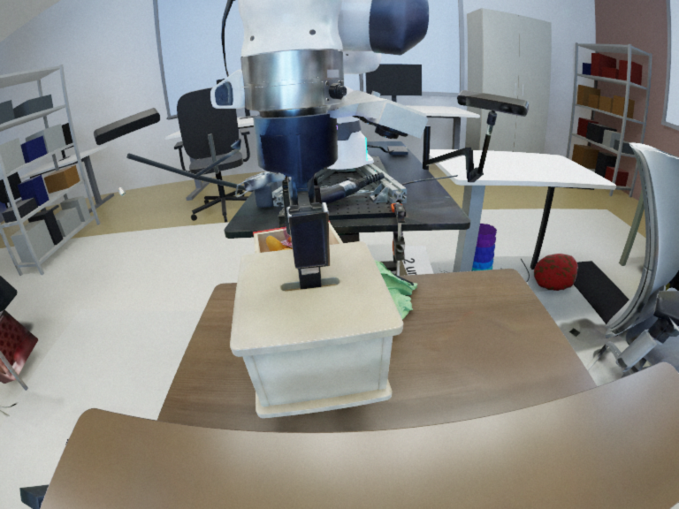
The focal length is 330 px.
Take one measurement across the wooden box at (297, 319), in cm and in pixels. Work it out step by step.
True size ≈ 14.7 cm
Opposite edges: (231, 328), (396, 307)
Apparent size = sqrt((396 - 231)^2 + (328 - 307)^2) = 166 px
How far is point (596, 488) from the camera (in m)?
0.15
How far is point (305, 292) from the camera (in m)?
0.31
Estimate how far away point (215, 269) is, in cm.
200.8
